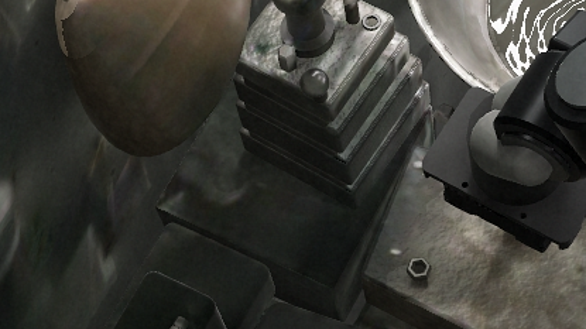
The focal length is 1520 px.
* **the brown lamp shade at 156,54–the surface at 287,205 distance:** 21.4 cm
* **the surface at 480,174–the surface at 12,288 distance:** 35.0 cm
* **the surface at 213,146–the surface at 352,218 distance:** 11.6 cm
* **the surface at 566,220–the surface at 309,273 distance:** 20.3 cm
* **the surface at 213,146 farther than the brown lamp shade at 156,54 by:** 20.5 cm
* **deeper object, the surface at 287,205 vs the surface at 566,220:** The surface at 287,205
